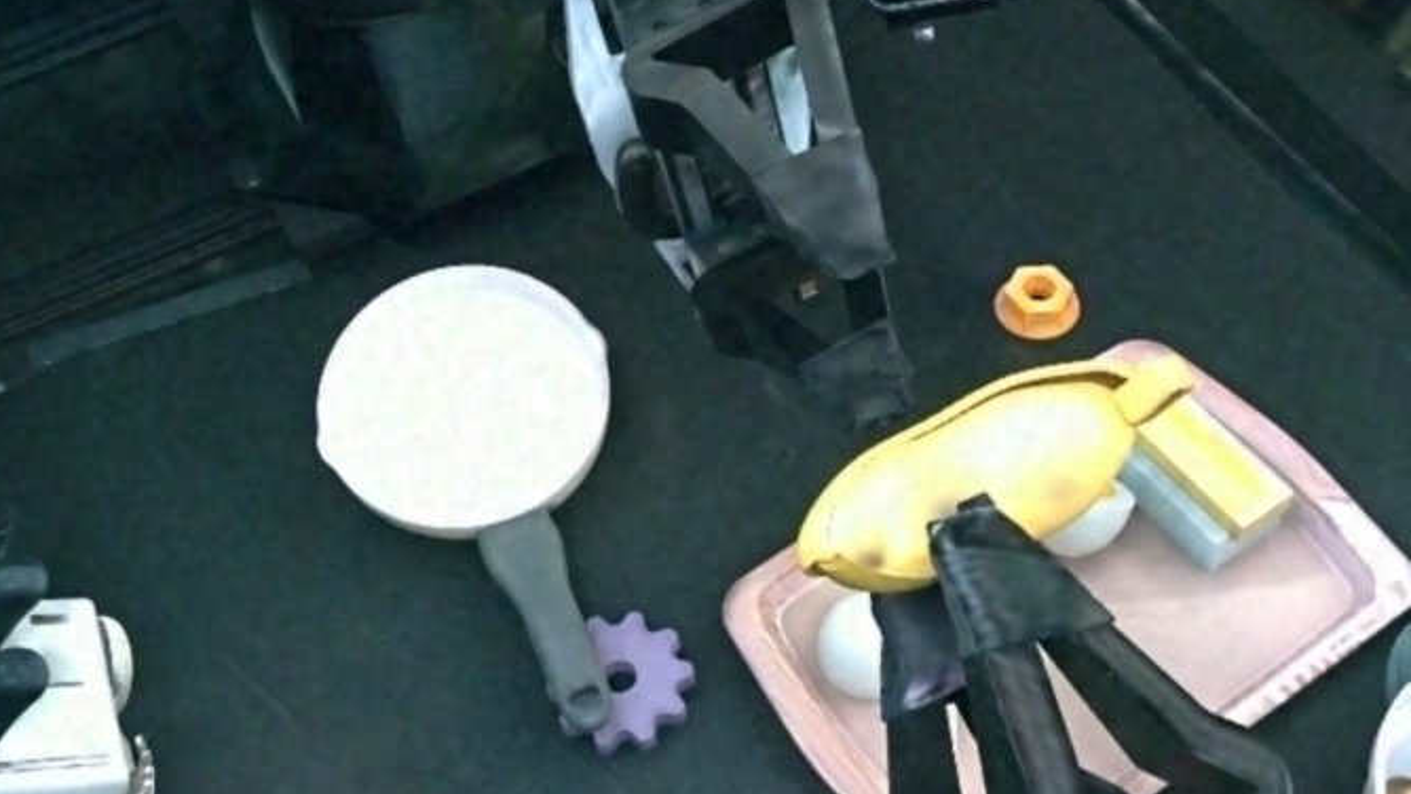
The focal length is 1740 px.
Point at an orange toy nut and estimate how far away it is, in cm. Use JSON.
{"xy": [1008, 309], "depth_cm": 72.1}
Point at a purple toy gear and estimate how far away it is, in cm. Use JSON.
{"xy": [668, 708], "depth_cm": 62.4}
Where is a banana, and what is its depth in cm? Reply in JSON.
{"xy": [890, 505], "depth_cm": 34.5}
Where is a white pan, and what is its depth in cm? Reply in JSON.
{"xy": [448, 400], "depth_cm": 71.9}
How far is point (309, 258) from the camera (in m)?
0.769
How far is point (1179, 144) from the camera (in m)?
0.773
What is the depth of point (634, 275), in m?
0.763
